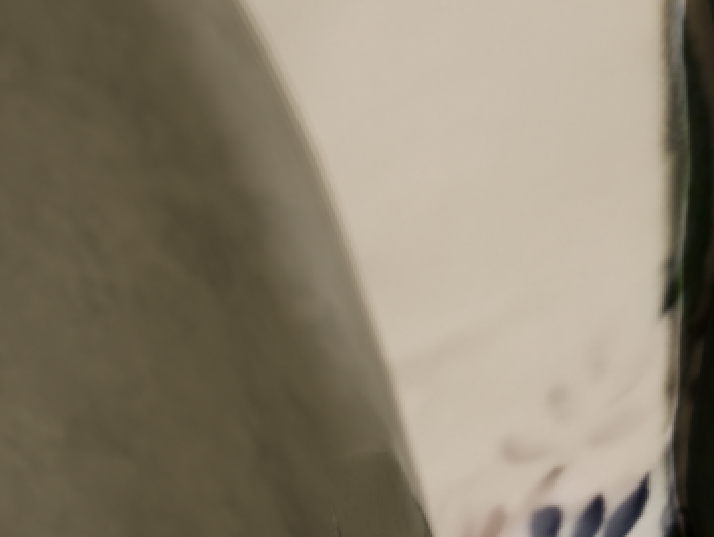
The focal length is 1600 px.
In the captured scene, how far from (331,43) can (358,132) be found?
33mm

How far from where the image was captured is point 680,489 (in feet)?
1.952

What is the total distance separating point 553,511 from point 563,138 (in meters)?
0.152

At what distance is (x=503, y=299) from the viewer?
476 mm

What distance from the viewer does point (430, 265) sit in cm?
45.2

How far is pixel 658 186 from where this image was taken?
48.9 centimetres

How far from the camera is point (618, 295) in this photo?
503 mm

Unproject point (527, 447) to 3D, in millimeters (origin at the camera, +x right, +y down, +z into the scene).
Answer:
(55, 57, 518)

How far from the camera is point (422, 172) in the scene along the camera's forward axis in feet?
1.426

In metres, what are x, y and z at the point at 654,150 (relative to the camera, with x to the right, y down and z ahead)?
(0.090, -0.036, 0.480)

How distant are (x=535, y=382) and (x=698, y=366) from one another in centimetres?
8.3

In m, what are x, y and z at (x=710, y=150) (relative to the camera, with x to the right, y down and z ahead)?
(0.111, -0.037, 0.497)

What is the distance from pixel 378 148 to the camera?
1.385 ft

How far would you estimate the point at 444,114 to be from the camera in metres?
0.428

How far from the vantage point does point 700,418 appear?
566 mm
